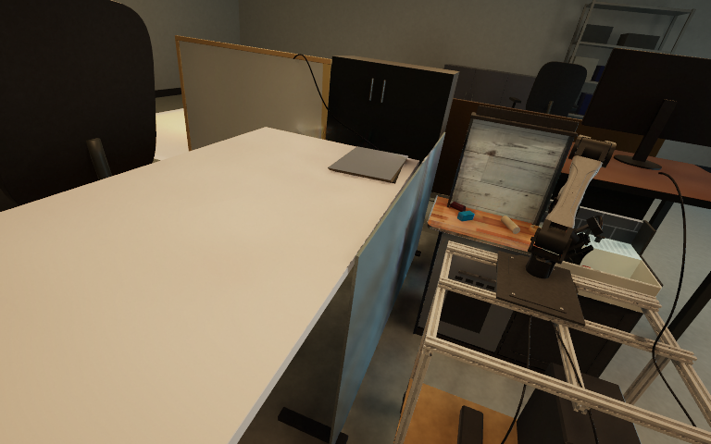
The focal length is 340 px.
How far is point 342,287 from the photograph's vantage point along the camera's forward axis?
5.583 ft

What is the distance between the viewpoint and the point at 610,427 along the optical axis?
0.73 meters

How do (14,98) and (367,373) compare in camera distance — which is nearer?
(14,98)

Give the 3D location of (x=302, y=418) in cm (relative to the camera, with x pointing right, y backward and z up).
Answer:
(-17.0, -108.5, -62.7)

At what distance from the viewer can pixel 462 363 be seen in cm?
137.2

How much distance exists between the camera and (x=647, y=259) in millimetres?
2333

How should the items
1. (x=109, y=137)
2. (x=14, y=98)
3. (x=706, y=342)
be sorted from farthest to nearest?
1. (x=706, y=342)
2. (x=109, y=137)
3. (x=14, y=98)

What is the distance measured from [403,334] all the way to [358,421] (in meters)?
0.44

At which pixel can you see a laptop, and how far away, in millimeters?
[379,167], 1170 millimeters

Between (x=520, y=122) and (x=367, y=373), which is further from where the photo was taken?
(x=367, y=373)

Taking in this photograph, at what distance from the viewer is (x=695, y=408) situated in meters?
1.32

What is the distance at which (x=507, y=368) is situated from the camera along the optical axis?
629 millimetres

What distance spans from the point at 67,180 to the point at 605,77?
217.7 centimetres

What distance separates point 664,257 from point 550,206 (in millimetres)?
1991

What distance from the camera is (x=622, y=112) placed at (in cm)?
163.6

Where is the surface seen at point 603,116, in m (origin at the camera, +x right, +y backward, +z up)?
(1.214, -1.668, 0.519)

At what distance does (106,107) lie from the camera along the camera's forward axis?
1.00 meters

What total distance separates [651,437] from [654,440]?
0.041ft
